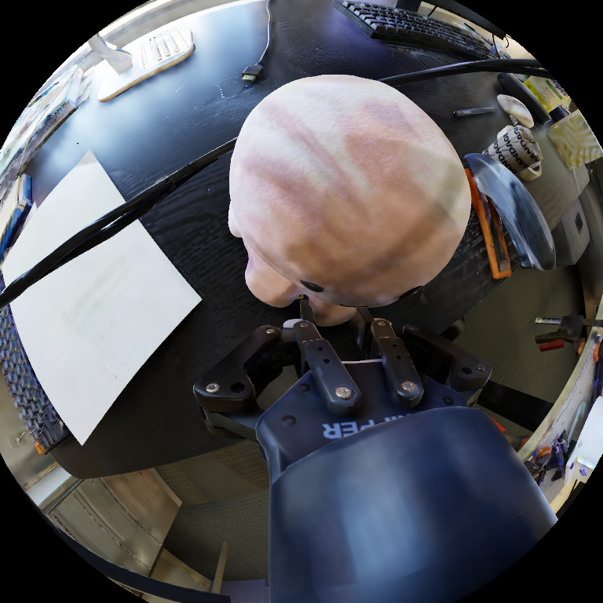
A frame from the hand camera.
From the viewpoint, the spot at pixel (554, 332) is farther than the spot at pixel (466, 381) by approximately 232 mm.
From the spot at pixel (194, 418) to the spot at pixel (554, 332) it is 714 mm.
A string stretched from the spot at pixel (385, 341) to the spot at pixel (230, 459) would measure 1130 mm.
A straight line from the spot at pixel (212, 275) to the spot at pixel (322, 84) would be 160 mm long.
Seen from the camera, the spot at pixel (230, 459) lies at a depth of 884 mm.
In this image, the depth of the spot at pixel (385, 341) is roughly 103 mm.
The depth of the spot at pixel (212, 275) is 181 mm.
The spot at pixel (322, 84) has a depth from the camera of 52 mm.
